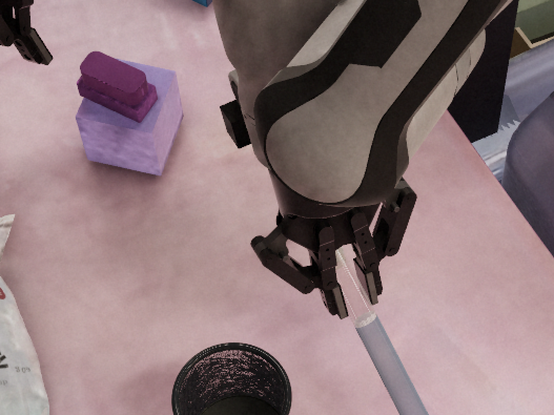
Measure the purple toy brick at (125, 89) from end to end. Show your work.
Real size ≈ 6.9 cm
Edges: (80, 68), (154, 103)
Size in pixels = sqrt((154 - 80)^2 + (103 - 68)^2) = 82 px
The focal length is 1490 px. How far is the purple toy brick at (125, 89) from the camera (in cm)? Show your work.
Distance from the camera = focal length * real size / size in pixels = 1490 * 6.9 / 82 = 125.4 cm
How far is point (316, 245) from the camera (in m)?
1.123
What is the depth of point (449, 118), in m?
1.363
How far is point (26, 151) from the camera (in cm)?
134.8
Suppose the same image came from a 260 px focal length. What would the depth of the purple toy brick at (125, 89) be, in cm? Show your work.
Distance from the camera = focal length * real size / size in pixels = 260 * 6.9 / 82 = 21.9 cm
